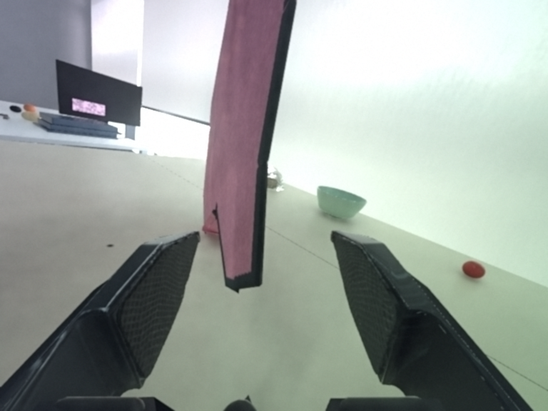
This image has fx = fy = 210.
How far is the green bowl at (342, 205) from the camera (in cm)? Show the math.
Actual span: about 11.4 cm
Edge pixels: (316, 196), (360, 210)
Span in the image = sqrt((360 - 316)^2 + (210 - 196)^2) = 46 px
Depth = focal length * actual span / span in the image = 210 * 11.4 / 46 = 52.0 cm
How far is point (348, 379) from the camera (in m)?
0.162
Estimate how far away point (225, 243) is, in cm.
16.8
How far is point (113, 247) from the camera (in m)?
0.240
